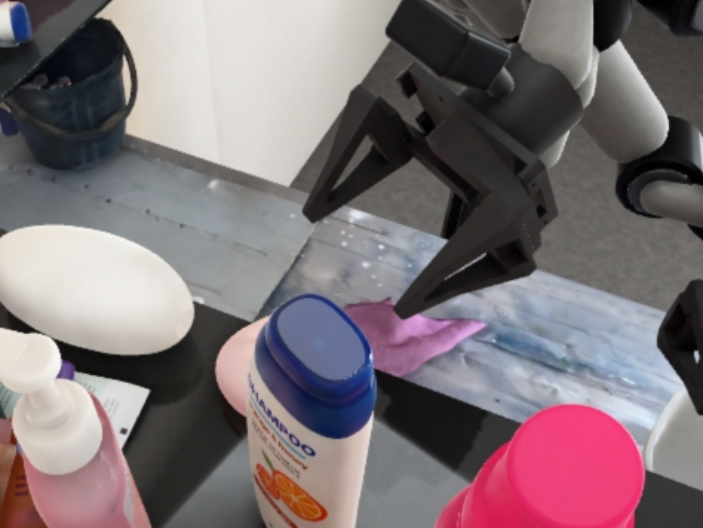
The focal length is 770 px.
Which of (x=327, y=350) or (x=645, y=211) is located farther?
(x=645, y=211)

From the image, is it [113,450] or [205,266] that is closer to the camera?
[113,450]

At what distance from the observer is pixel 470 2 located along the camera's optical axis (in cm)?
53.1

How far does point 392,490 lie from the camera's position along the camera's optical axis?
1.400ft

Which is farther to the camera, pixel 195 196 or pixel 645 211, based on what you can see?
pixel 195 196

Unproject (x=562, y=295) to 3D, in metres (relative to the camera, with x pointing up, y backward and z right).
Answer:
(-0.036, -0.901, 0.242)

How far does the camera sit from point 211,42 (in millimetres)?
1534

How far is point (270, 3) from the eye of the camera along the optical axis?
174.1 cm

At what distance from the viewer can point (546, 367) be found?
0.834 metres

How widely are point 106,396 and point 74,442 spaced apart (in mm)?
170

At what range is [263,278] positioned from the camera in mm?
883

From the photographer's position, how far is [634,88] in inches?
22.18

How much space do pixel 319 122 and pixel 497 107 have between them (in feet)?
6.465

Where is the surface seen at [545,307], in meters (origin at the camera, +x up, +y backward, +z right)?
(-0.049, -0.888, 0.218)

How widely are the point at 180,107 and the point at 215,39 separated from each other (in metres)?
0.170

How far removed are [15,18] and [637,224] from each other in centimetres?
192.1

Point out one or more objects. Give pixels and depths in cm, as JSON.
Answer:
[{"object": "white shampoo bottle", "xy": [316, 487], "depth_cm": 31.6}]

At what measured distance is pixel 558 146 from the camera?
2.916 ft
